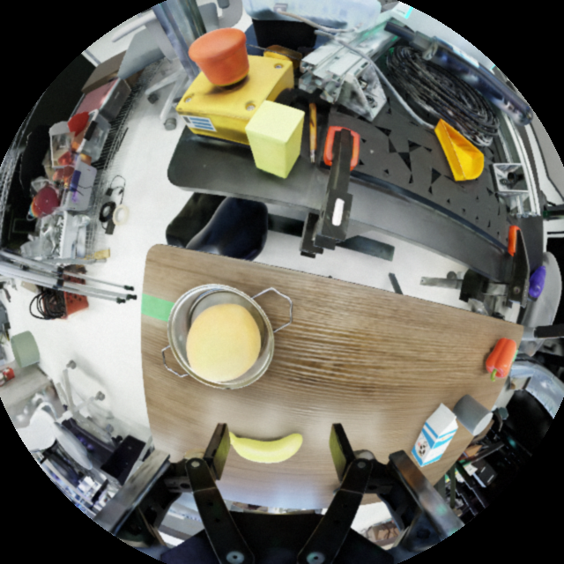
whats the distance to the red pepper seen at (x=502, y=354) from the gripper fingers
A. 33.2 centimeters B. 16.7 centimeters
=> A
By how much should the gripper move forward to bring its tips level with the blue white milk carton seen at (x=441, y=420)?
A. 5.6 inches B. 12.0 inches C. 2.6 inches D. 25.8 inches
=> C
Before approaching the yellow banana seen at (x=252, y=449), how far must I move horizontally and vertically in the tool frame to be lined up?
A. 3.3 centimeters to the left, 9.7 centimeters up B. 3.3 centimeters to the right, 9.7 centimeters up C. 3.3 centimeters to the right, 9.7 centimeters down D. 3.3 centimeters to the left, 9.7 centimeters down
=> D
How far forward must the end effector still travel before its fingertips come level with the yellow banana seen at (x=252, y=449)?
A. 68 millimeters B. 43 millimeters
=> A
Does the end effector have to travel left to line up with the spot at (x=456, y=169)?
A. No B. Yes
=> A
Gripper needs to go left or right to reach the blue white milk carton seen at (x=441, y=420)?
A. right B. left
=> A
